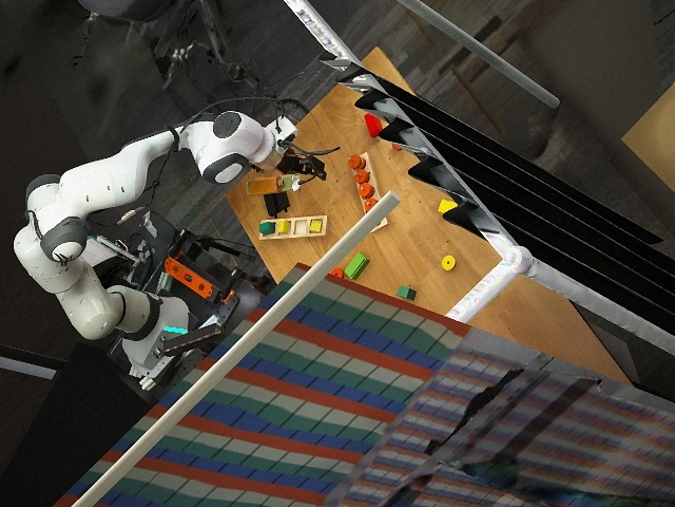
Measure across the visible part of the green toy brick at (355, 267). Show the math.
Real size ≈ 6.6 cm
Opposite edges: (349, 276), (365, 255)
Apparent size = √((365 - 349)² + (276 - 255)²) = 26 px
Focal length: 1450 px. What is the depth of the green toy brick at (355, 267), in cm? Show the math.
Distance from the camera = focal length · real size / apparent size = 1450 · 6.6 / 26 = 368.1 cm
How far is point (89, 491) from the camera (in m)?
1.745
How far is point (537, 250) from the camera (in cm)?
253.9
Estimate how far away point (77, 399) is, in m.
3.911
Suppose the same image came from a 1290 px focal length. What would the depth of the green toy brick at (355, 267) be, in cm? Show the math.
Distance from the camera = focal length · real size / apparent size = 1290 · 6.6 / 26 = 327.5 cm
